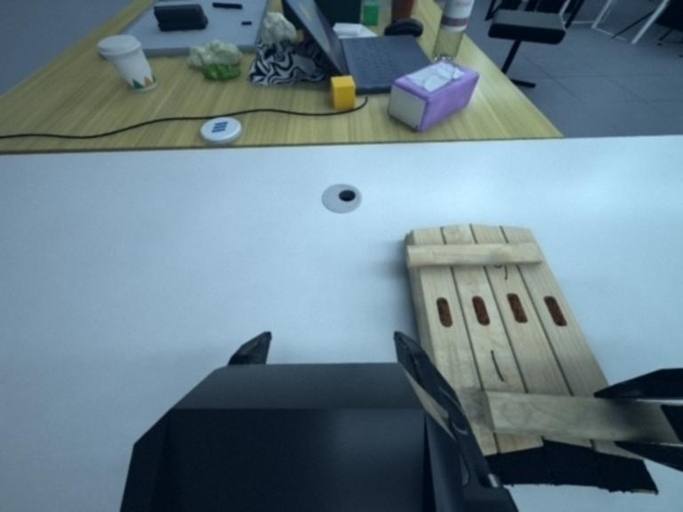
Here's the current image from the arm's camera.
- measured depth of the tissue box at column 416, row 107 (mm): 425
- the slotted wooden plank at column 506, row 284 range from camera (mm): 247
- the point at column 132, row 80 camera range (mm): 529
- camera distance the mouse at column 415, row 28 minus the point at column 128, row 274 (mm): 375
